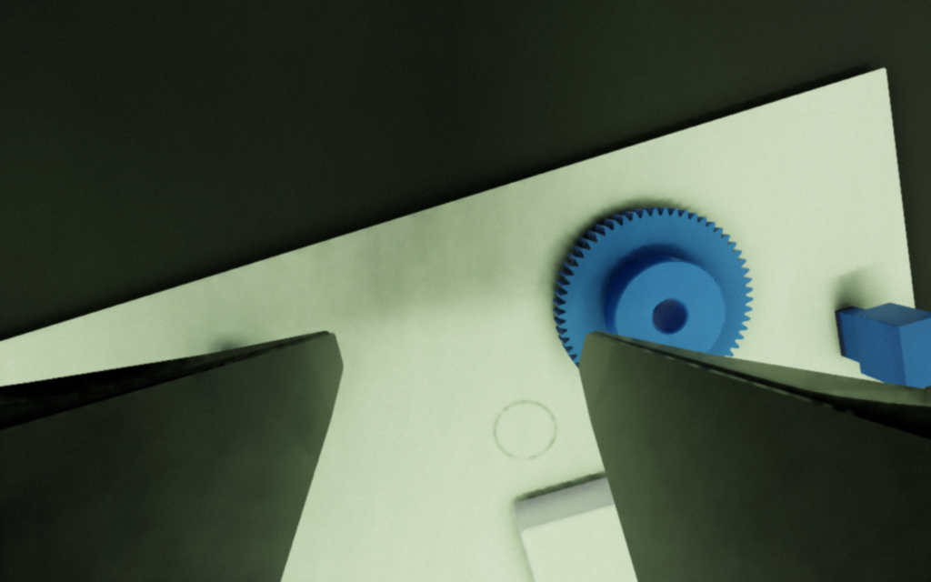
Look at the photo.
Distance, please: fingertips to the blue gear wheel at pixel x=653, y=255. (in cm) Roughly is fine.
Something like 8 centimetres.
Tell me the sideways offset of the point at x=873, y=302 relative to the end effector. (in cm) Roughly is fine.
Just about 14 centimetres right.
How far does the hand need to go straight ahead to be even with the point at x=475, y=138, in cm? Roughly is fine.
About 8 centimetres along the axis.
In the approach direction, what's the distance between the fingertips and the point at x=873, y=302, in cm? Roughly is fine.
5 centimetres more.
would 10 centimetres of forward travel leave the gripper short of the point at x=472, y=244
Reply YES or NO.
NO
